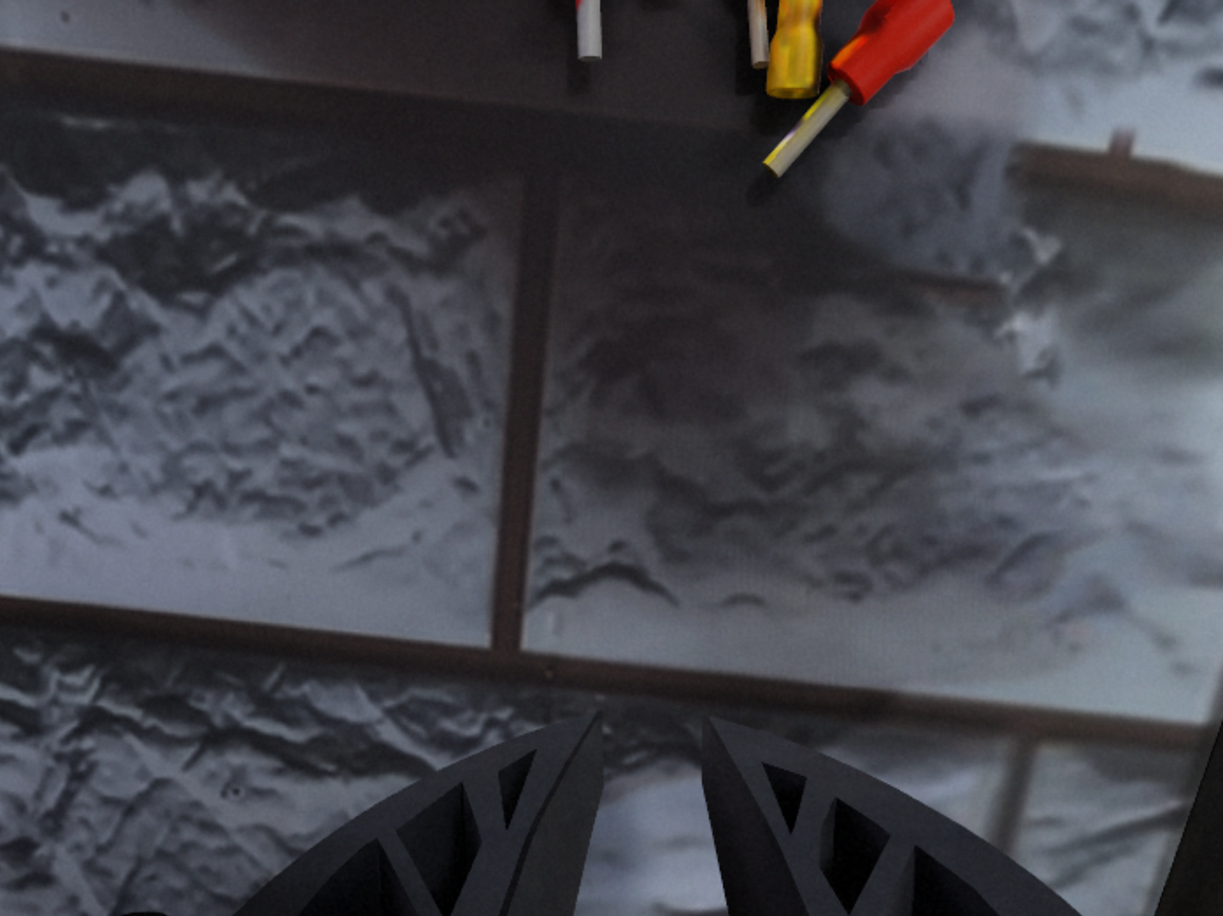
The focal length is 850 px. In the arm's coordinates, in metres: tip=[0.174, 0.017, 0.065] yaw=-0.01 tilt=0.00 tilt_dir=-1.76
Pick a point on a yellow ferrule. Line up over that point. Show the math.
Yellow ferrule: at (795, 23)
Going straight down, the gripper lands at: (647, 669)
Gap right in the image ≈ 0.023 m
Gap up in the image ≈ 0.105 m
Image right, in the arm's axes = (cos(yaw), sin(yaw)) = (cos(-0.01), sin(-0.01)) = (1.000, -0.010)
Image up, in the arm's axes = (-sin(yaw), cos(yaw)) = (0.010, 1.000)
Move = gap right · image right + gap up · image up = 0.023 · (1.000, -0.010) + 0.105 · (0.010, 1.000) = (0.024, 0.105) m
Goal = tip + move = (0.174, 0.017) + (0.024, 0.105) = (0.198, 0.122) m
Length of the move = √(0.024² + 0.105²) = 0.108 m
Already lined up (within 0.02 m)? 0.108 ≥ 0.02, so no
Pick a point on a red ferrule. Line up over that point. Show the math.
Red ferrule: at (909, 28)
Going straight down, the gripper lands at: (647, 669)
Gap right in the image ≈ 0.038 m
Gap up in the image ≈ 0.103 m
Image right, in the arm's axes = (cos(yaw), sin(yaw)) = (cos(-0.01), sin(-0.01)) = (1.000, -0.010)
Image up, in the arm's axes = (-sin(yaw), cos(yaw)) = (0.010, 1.000)
Move = gap right · image right + gap up · image up = 0.038 · (1.000, -0.010) + 0.103 · (0.010, 1.000) = (0.039, 0.103) m
Goal = tip + move = (0.174, 0.017) + (0.039, 0.103) = (0.213, 0.120) m
Length of the move = √(0.039² + 0.103²) = 0.110 m
Already lined up (within 0.02 m)? 0.110 ≥ 0.02, so no
